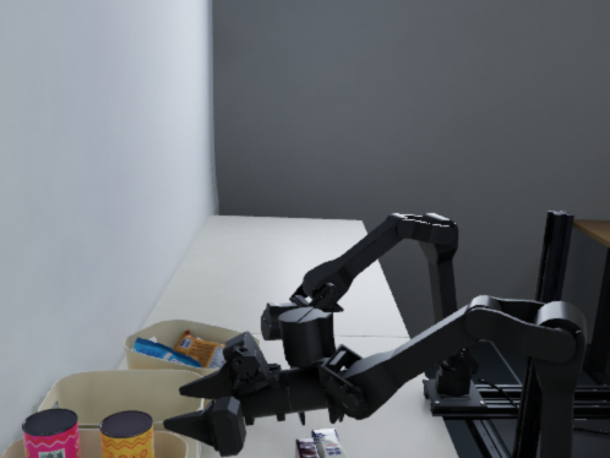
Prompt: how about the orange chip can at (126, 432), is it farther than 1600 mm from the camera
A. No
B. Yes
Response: A. No

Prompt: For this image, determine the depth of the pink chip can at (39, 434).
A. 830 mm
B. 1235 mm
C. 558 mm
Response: A. 830 mm

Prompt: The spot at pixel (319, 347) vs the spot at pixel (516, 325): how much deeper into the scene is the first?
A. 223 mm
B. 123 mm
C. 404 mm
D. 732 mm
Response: B. 123 mm

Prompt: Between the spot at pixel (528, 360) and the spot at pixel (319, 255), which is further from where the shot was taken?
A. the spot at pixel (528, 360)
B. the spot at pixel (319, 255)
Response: B. the spot at pixel (319, 255)

